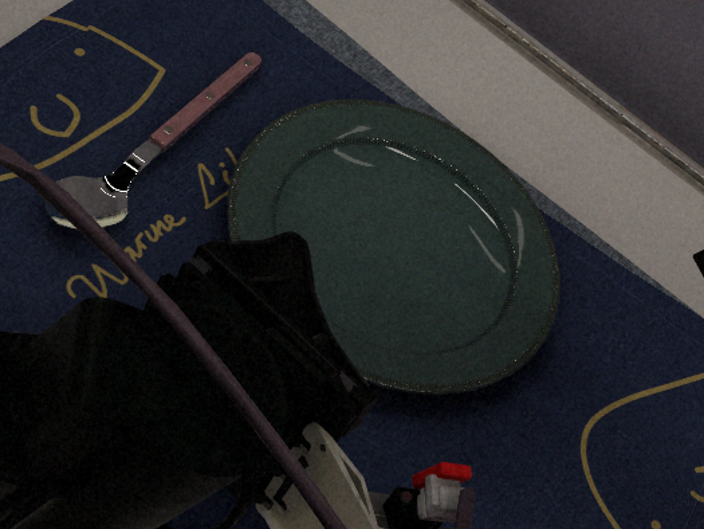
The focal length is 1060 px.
Prompt: Assess if the point at (38, 414) is at a larger distance from the camera than the point at (648, 400).
A) Yes
B) No
Response: B

Prompt: Tell me how far into the scene the spoon located at (106, 189) sits, measured from the camera.
A) 632 cm
B) 64 cm
C) 295 cm
D) 137 cm
Response: B

Prompt: Any idea how far the spoon located at (106, 189) is from the point at (166, 275)?
A) 72 cm
B) 40 cm
C) 22 cm
Response: C

Prompt: Assess if the point at (547, 156) is at a larger distance from the camera than the point at (166, 275).
A) Yes
B) No
Response: A

Prompt: Depth of the point at (368, 431) from the viewer?
A) 61 cm
B) 140 cm
C) 213 cm
D) 92 cm
Response: A

Prompt: What is the depth value of the point at (541, 263)?
A) 160 cm
B) 106 cm
C) 242 cm
D) 70 cm
Response: D

